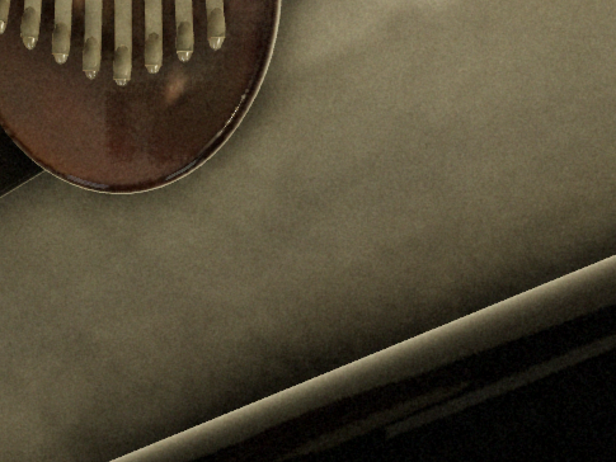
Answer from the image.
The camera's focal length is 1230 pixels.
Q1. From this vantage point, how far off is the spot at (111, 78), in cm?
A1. 21.7 cm

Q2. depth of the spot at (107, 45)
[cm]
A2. 21.6 cm

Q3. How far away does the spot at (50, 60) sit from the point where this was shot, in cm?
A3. 21.7 cm

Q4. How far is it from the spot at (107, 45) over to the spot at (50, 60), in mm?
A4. 11 mm

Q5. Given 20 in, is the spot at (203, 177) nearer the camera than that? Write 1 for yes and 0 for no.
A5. 1

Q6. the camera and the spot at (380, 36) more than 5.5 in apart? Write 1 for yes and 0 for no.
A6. 1

